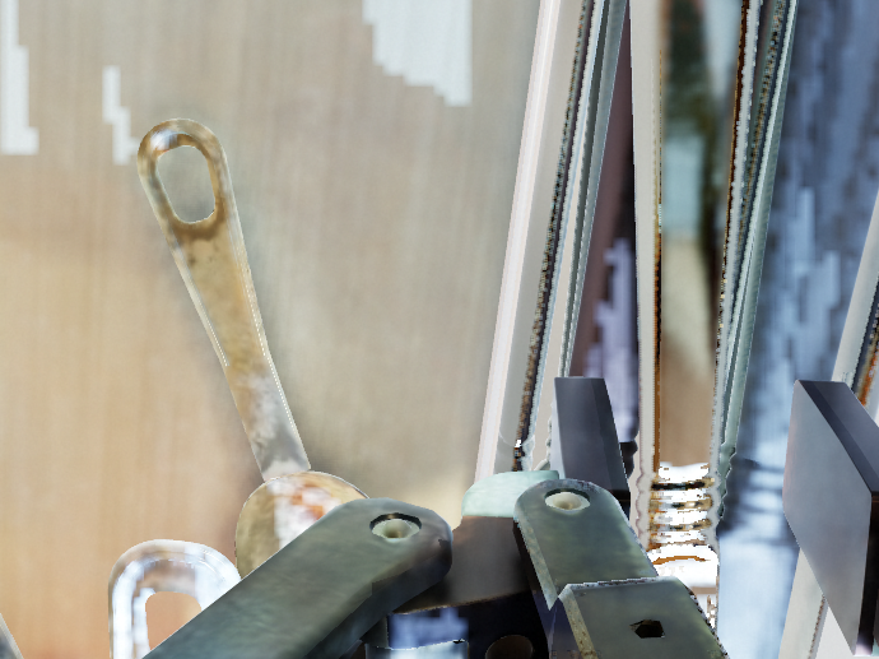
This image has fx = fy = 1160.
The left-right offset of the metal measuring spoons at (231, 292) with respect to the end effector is 8 cm to the left.
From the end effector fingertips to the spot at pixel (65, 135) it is 12 cm.
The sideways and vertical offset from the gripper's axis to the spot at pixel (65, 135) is 11 cm to the left and 4 cm up.
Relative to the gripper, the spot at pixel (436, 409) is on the left.
